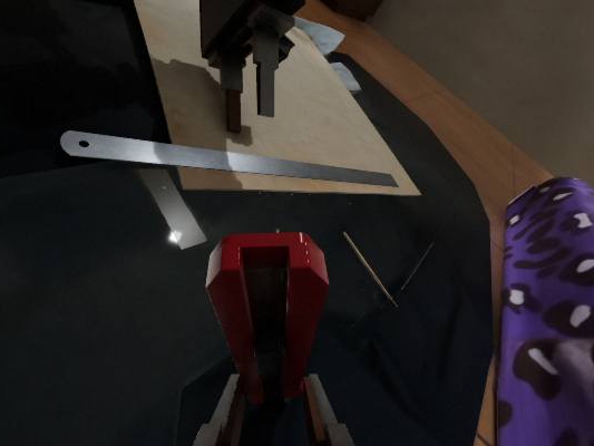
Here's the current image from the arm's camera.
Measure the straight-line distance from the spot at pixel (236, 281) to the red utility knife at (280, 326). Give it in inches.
1.5 in

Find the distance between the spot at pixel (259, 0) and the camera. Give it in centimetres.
25.7 cm

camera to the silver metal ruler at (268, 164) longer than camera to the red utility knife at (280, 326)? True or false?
true

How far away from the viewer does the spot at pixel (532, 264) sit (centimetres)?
48.0 cm

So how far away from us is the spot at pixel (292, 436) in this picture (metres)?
0.183 m

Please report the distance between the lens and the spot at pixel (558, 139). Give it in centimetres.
146.2 cm

